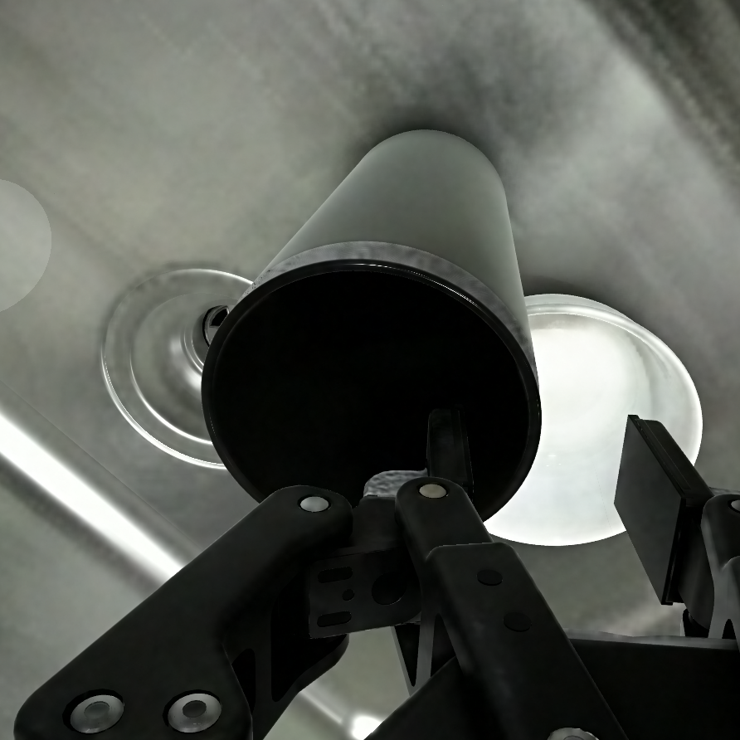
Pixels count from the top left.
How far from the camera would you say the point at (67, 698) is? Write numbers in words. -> eight centimetres
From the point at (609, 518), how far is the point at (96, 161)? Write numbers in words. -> twenty-eight centimetres
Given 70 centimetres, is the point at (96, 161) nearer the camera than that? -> yes
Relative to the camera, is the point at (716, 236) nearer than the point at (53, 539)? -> yes
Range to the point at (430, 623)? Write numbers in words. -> ten centimetres
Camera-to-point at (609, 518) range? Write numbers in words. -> thirty-four centimetres
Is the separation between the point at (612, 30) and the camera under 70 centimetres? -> yes
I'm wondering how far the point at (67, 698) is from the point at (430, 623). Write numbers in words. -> five centimetres
